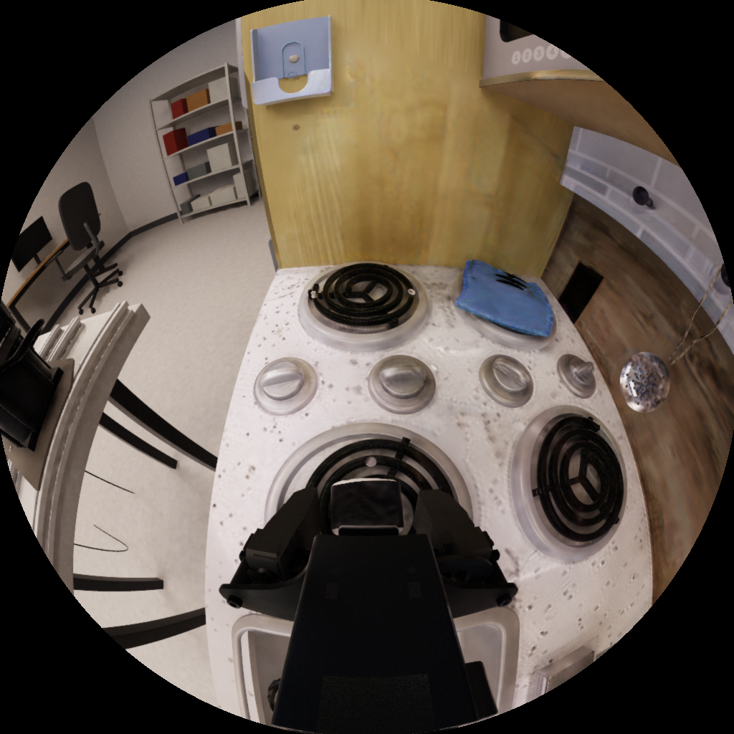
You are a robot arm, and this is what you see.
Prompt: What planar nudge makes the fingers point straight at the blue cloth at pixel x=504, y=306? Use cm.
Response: right: 14.0 centimeters / up: 11.7 centimeters

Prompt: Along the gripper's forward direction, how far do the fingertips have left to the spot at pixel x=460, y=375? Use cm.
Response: approximately 9.7 centimeters

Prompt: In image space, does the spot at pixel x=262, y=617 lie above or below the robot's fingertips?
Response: below

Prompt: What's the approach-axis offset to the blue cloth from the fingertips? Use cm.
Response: approximately 13.2 centimeters

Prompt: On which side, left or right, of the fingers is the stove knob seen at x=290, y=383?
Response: left

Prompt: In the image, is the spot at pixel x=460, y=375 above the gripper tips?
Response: yes

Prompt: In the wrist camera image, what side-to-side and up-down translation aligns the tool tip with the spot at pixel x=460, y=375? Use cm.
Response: right: 7.8 centimeters / up: 5.1 centimeters

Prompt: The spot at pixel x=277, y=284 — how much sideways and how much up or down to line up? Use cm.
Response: left: 10.9 centimeters / up: 14.6 centimeters

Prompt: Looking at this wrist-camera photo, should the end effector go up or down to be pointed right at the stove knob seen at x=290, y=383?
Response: up

